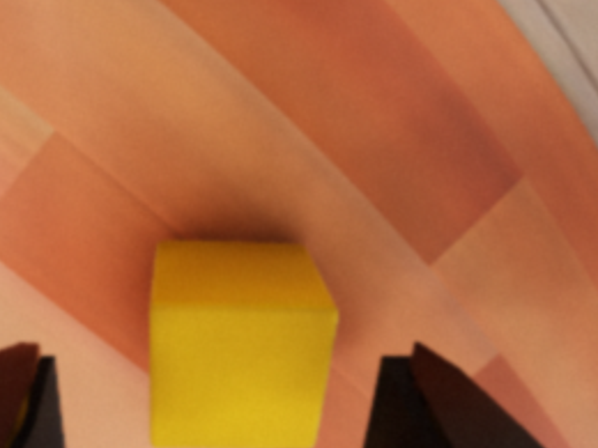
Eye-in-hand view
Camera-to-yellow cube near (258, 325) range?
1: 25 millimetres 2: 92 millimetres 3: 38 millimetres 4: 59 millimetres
2
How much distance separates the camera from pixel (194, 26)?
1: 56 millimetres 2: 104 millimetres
2
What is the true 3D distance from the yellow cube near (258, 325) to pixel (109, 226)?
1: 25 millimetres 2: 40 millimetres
2
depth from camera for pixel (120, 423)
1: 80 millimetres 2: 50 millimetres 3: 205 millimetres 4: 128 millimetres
4
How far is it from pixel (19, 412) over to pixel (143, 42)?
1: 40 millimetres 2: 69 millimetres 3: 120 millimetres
2
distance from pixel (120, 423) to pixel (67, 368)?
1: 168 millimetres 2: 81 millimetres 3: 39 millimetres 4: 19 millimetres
4
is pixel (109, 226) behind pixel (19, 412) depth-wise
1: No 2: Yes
2
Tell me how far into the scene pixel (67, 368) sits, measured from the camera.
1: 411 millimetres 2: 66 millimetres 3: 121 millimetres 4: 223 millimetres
3
